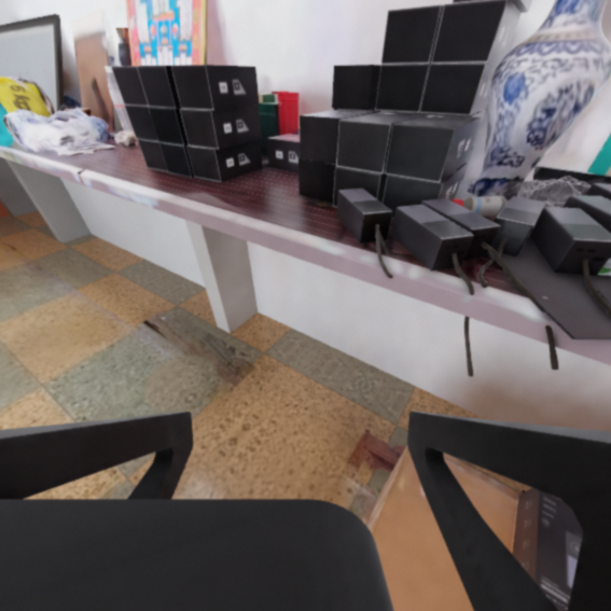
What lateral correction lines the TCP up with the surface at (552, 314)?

Right by 11.5 in

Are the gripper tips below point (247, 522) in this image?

No

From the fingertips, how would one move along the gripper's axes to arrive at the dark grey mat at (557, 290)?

Right by 13.1 in, then up by 2.0 in, then forward by 10.7 in

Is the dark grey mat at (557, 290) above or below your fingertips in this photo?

Above

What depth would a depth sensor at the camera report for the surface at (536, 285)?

~14.5 in

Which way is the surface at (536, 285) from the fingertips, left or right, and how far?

Right by 12.3 in

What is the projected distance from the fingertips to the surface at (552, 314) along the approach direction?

~9.1 in

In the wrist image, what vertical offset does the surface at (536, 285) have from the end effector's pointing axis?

Up by 2.2 in

